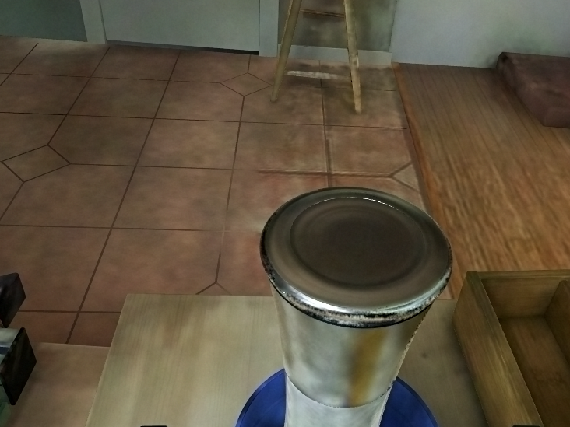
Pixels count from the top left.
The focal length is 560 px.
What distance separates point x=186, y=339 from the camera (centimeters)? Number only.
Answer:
39.3
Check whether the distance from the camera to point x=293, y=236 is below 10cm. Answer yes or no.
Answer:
no
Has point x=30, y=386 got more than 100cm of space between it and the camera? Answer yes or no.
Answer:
no
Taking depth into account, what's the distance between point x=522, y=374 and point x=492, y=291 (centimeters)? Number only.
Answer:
5.8
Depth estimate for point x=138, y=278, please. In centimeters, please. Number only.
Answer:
171.9
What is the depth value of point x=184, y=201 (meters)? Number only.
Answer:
2.020
